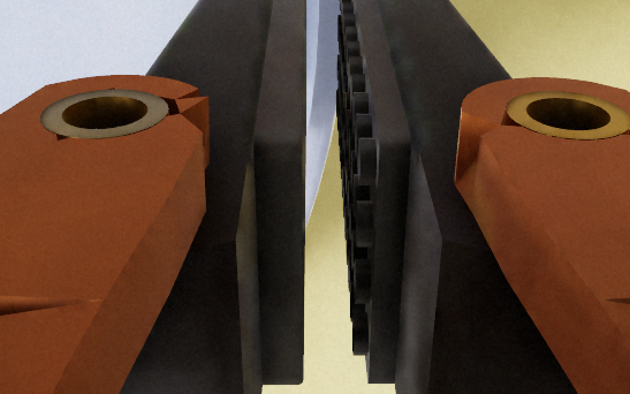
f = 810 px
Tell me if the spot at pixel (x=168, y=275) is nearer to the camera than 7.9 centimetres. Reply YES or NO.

YES

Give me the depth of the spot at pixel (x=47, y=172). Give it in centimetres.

3.4 centimetres

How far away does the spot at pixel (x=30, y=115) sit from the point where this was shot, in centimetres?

3.9 centimetres

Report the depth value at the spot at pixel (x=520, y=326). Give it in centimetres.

3.9 centimetres

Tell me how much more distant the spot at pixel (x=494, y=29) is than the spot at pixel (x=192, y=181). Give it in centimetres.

16.4 centimetres

